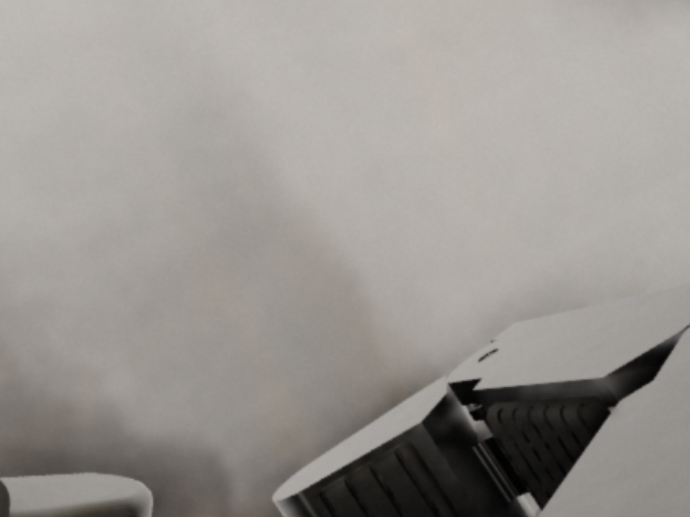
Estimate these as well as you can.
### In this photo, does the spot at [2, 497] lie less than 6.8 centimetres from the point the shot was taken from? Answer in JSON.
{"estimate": false}

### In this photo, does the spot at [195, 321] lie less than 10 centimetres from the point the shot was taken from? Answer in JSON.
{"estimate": false}

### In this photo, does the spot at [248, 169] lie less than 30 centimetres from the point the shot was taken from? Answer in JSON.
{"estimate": true}

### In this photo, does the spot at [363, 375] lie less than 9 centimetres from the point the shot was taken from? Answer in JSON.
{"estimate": false}

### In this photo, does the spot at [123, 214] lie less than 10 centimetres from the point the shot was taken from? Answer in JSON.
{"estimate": false}

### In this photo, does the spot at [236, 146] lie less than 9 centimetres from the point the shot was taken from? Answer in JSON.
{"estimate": false}

